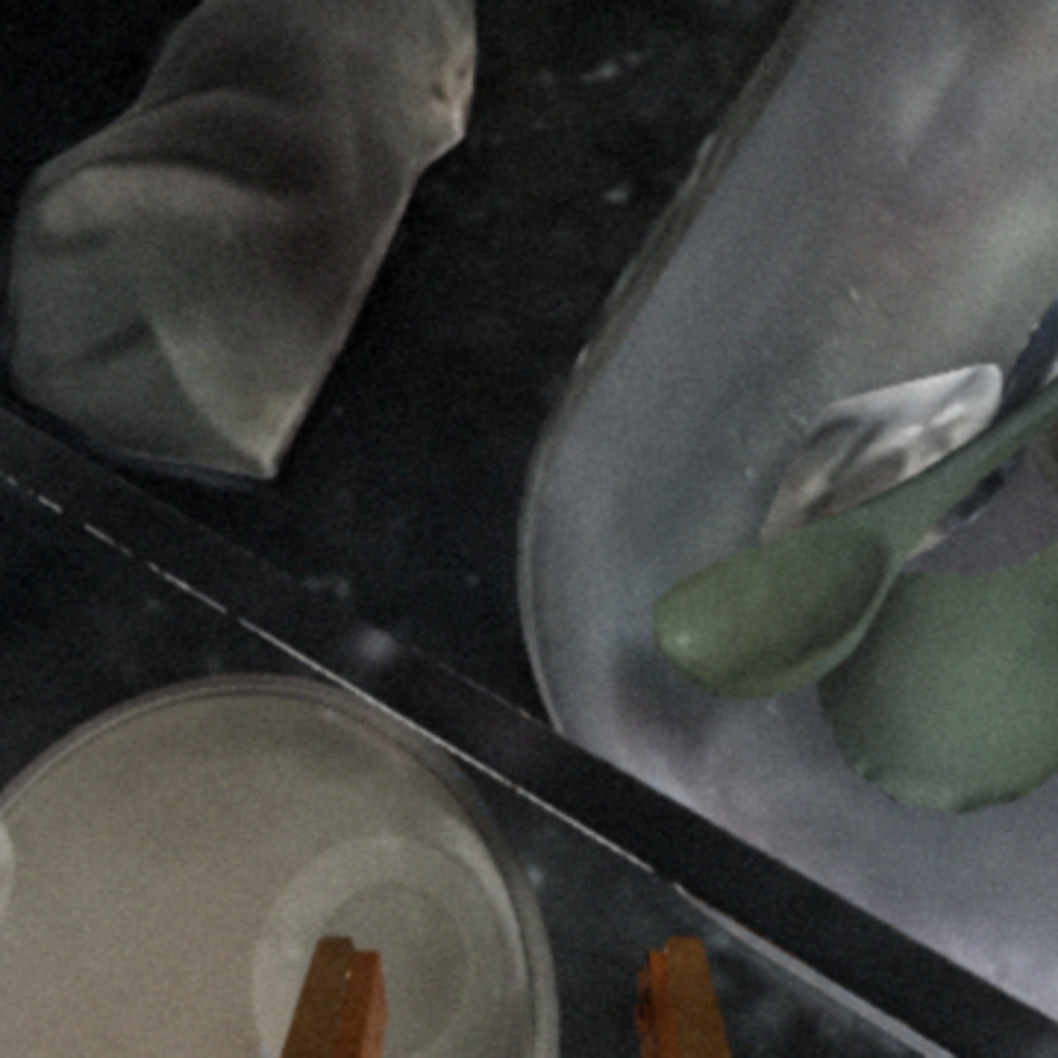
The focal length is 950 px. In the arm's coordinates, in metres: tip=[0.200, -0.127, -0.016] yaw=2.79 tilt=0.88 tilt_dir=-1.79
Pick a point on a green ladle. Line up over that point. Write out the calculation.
Green ladle: at (1012, 700)
Spot straight below the gripper: (533, 965)
Error right in the image ~ 0.112 m
Error up in the image ~ 0.056 m
Image right, in the arm's axes = (cos(yaw), sin(yaw)) = (cos(2.79), sin(2.79)) = (-0.939, 0.344)
Image up, in the arm's axes = (-sin(yaw), cos(yaw)) = (-0.344, -0.939)
Move = error right * image right + error up * image up = 0.112 * (-0.939, 0.344) + 0.056 * (-0.344, -0.939) = (-0.124, -0.014) m
Target = tip + move = (0.200, -0.127) + (-0.124, -0.014) = (0.076, -0.141) m
Length of the move = sqrt((-0.124)**2 + (-0.014)**2) = 0.125 m
Lined up to begin with (within 0.02 m)? 0.125 >= 0.02, so no
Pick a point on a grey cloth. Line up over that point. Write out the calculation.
Grey cloth: at (292, 177)
Spot straight below the gripper: (533, 965)
Error right in the image ~ -0.048 m
Error up in the image ~ 0.139 m
Image right, in the arm's axes = (cos(yaw), sin(yaw)) = (cos(2.79), sin(2.79)) = (-0.939, 0.344)
Image up, in the arm's axes = (-sin(yaw), cos(yaw)) = (-0.344, -0.939)
Move = error right * image right + error up * image up = -0.048 * (-0.939, 0.344) + 0.139 * (-0.344, -0.939) = (-0.003, -0.147) m
Target = tip + move = (0.200, -0.127) + (-0.003, -0.147) = (0.197, -0.274) m
Length of the move = sqrt((-0.003)**2 + (-0.147)**2) = 0.147 m
Lined up to begin with (within 0.02 m)? 0.147 >= 0.02, so no
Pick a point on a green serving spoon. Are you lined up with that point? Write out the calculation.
Green serving spoon: at (850, 556)
Spot straight below the gripper: (533, 965)
Error right in the image ~ 0.073 m
Error up in the image ~ 0.099 m
Image right, in the arm's axes = (cos(yaw), sin(yaw)) = (cos(2.79), sin(2.79)) = (-0.939, 0.344)
Image up, in the arm's axes = (-sin(yaw), cos(yaw)) = (-0.344, -0.939)
Move = error right * image right + error up * image up = 0.073 * (-0.939, 0.344) + 0.099 * (-0.344, -0.939) = (-0.103, -0.068) m
Target = tip + move = (0.200, -0.127) + (-0.103, -0.068) = (0.097, -0.195) m
Length of the move = sqrt((-0.103)**2 + (-0.068)**2) = 0.123 m
Lined up (within 0.02 m)? 0.123 >= 0.02, so no
